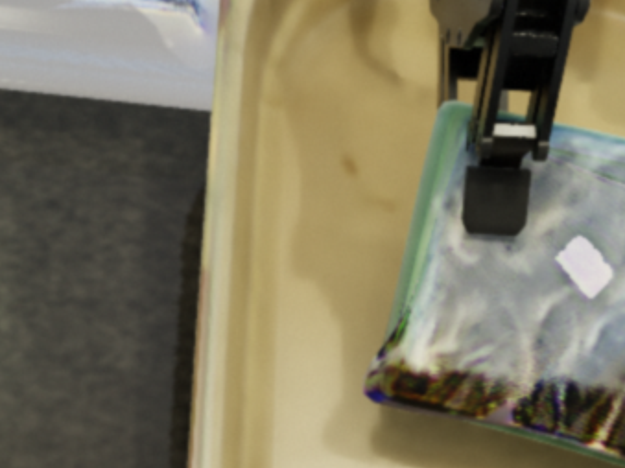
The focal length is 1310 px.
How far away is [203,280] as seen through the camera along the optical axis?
1.211ft

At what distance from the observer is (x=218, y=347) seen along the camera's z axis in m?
0.361

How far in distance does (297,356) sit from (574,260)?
0.300ft

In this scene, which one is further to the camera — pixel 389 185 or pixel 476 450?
pixel 389 185

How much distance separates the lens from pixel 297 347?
0.404 meters

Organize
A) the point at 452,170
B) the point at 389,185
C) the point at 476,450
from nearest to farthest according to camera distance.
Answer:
1. the point at 452,170
2. the point at 476,450
3. the point at 389,185

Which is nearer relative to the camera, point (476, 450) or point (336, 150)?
point (476, 450)

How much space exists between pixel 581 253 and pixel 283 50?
135 mm

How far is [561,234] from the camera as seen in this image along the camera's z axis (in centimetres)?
36.6

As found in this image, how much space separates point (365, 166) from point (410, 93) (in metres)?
0.035

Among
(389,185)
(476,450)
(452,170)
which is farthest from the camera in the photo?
(389,185)

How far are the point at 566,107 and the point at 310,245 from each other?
0.112 meters

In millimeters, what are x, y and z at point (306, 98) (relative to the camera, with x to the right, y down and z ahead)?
(-2, -46, 443)

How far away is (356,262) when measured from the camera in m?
0.420

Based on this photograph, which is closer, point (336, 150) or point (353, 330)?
point (353, 330)

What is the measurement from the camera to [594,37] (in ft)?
1.572

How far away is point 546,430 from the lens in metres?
0.370

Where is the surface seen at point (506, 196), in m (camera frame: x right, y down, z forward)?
(0.053, -0.010, 0.358)

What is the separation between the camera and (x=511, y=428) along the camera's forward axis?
375 mm

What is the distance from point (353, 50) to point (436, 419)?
135 millimetres

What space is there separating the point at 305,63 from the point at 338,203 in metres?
0.054

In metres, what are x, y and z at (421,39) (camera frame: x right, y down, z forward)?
(0.039, -0.069, 0.464)

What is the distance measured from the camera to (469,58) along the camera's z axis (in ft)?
1.268
